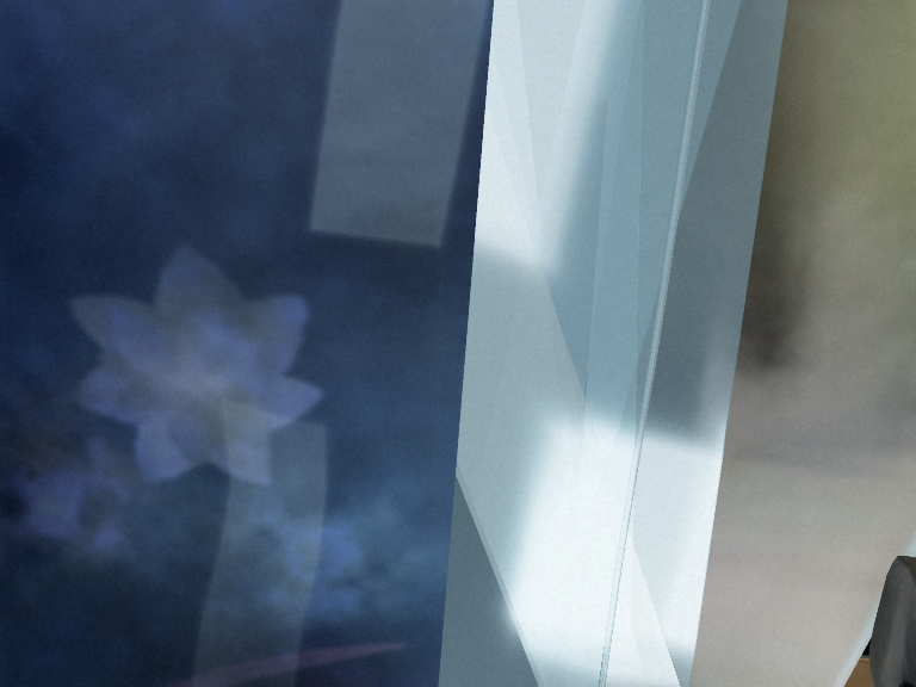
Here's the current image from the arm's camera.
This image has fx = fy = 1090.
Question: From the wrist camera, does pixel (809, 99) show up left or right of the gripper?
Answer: right

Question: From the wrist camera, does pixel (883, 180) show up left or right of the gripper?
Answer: right

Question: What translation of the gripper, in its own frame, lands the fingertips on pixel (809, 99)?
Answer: 0.040 m to the right, 0.046 m up and 0.024 m forward

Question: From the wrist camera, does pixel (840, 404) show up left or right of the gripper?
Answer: right

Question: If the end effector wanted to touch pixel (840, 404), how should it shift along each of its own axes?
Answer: 0.049 m to the right, 0.011 m up and 0.025 m forward

